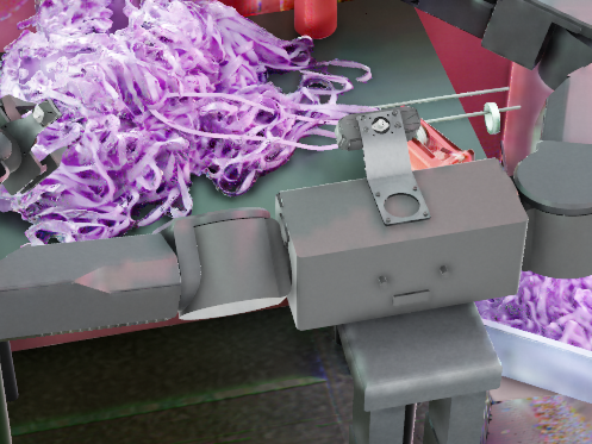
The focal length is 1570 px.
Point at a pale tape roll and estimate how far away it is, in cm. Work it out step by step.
Pixel: (493, 125)
Endpoints: (491, 102), (491, 134)
Size in pixels = 134 - 102 = 32 px
Real size: about 4.7 cm
Distance = focal length * real size / size in pixels = 1570 * 4.7 / 32 = 230.6 cm
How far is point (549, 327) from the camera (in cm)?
248.4
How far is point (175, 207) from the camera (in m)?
2.18
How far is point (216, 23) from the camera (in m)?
2.38
